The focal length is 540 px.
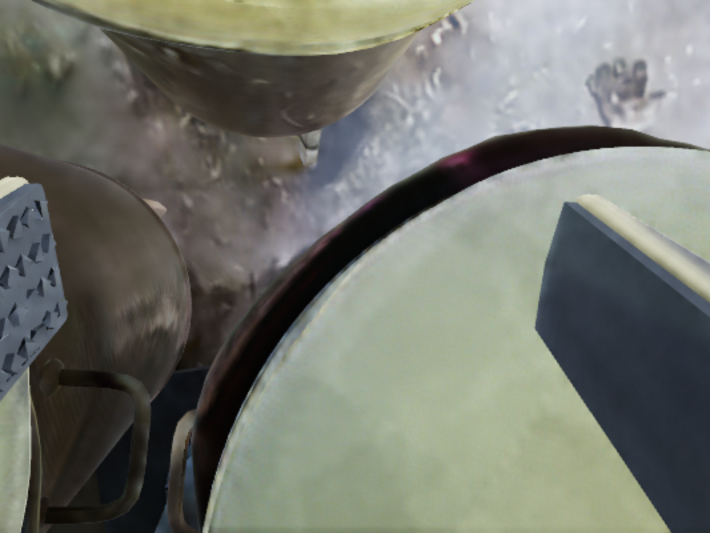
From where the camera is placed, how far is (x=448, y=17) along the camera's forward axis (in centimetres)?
103.0

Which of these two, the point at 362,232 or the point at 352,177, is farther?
the point at 352,177

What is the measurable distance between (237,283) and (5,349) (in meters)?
0.95

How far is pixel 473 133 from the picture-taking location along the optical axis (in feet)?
3.45

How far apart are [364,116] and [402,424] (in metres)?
0.86

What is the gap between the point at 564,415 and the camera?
231 mm

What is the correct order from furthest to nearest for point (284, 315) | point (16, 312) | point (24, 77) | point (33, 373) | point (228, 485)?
point (24, 77) > point (33, 373) > point (284, 315) > point (228, 485) > point (16, 312)

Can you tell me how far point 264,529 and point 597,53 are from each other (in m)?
1.12

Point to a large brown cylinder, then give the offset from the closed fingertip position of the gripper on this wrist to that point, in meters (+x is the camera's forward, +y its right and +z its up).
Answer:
[248,400], offset (0.138, -0.037, -0.058)

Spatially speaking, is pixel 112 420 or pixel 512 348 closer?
pixel 512 348

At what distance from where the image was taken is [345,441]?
0.740 feet

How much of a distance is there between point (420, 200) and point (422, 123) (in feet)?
2.69

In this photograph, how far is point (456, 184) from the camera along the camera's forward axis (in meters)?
0.26

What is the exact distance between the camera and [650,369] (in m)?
0.07

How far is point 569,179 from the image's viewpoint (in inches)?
9.29

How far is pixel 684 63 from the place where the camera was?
3.590ft

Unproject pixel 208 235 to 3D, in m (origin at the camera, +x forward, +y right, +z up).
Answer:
(0.992, -0.272, 0.058)

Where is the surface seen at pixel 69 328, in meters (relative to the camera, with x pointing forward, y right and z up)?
(0.348, -0.188, -0.041)
